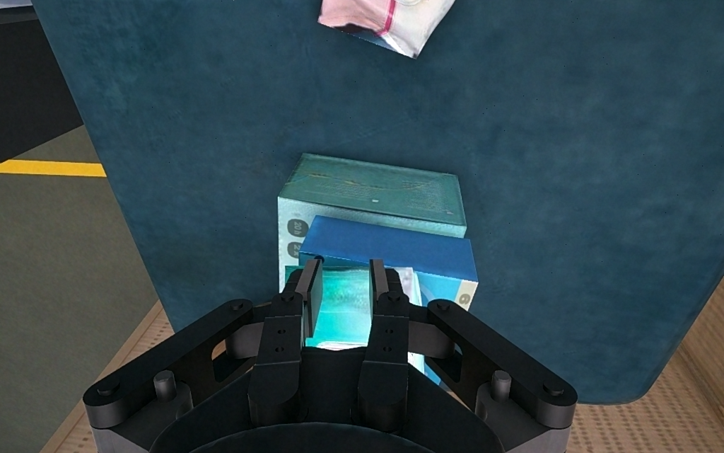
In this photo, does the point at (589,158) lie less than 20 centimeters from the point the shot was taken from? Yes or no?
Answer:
no
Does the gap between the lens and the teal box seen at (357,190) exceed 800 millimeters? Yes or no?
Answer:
no
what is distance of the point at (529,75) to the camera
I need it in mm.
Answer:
It's roughly 333 millimeters from the lens.
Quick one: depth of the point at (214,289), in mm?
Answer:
Looks like 533 millimeters.
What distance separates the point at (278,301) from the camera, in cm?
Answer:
Maybe 14.7 centimeters.
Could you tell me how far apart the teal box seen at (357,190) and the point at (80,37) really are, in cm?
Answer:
Approximately 30.1 centimeters.
